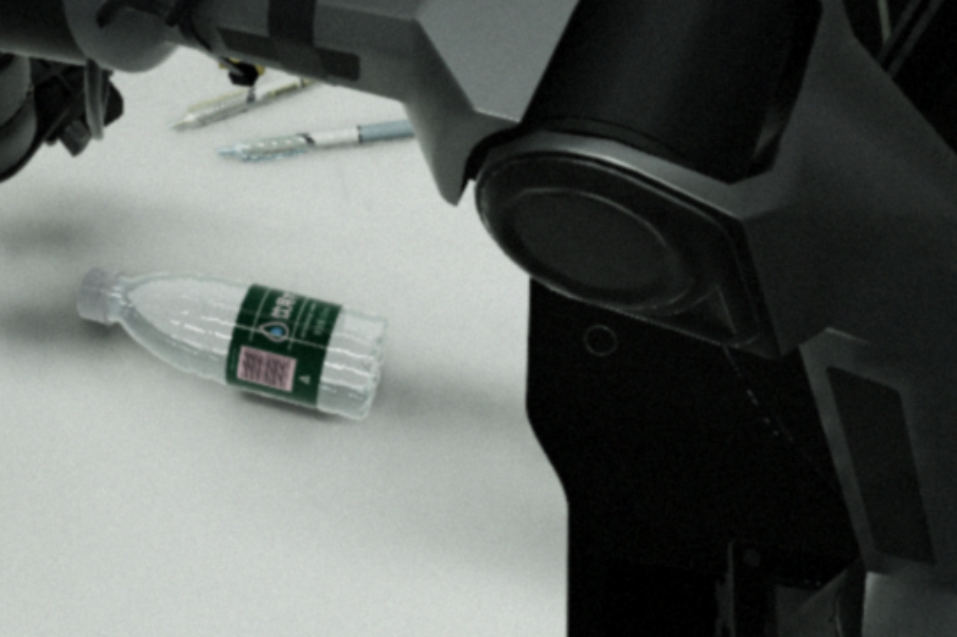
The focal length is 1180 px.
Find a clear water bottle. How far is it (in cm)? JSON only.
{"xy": [275, 329], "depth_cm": 64.3}
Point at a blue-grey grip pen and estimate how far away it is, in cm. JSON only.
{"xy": [298, 145], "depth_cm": 77.4}
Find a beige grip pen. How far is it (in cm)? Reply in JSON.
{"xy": [287, 81], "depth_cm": 80.0}
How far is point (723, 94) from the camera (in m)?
0.283
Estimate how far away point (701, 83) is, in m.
0.281
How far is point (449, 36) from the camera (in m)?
0.294
